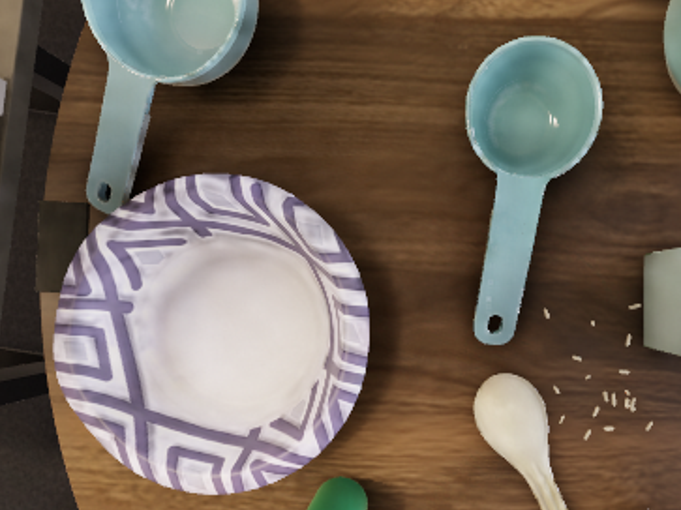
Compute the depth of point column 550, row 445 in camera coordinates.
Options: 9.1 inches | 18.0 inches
9.1 inches
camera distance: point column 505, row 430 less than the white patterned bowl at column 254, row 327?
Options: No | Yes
Yes
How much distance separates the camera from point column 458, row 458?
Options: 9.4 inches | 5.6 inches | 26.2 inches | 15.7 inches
9.4 inches
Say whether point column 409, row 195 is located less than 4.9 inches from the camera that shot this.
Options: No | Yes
No
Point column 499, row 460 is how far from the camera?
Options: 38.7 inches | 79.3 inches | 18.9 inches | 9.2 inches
9.2 inches
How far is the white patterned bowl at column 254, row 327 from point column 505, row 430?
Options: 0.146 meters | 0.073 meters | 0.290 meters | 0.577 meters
0.146 meters
